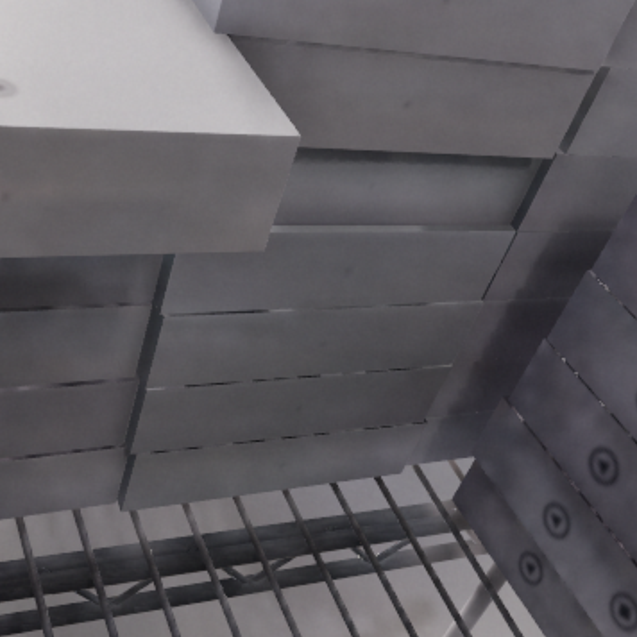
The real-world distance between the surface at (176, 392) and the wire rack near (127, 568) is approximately 6.4 centimeters.
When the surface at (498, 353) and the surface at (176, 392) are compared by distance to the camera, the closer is the surface at (176, 392).
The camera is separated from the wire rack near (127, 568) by 31.6 centimeters.
